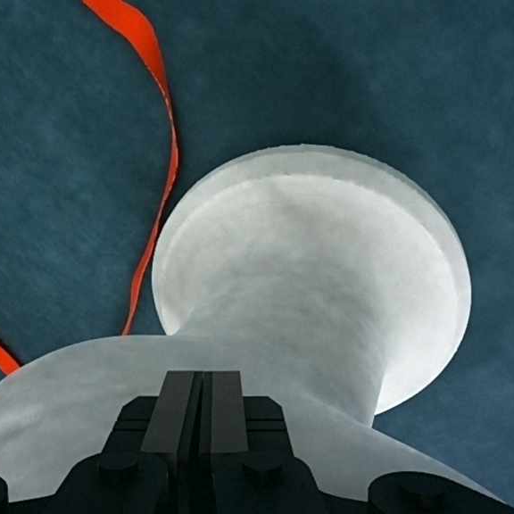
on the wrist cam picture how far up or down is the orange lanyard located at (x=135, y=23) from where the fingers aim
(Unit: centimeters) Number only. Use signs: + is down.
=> -11.5
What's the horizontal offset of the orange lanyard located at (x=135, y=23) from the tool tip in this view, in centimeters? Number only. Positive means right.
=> -4.3
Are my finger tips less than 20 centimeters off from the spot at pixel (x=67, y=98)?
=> no
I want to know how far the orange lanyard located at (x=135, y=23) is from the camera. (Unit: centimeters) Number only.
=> 32.8
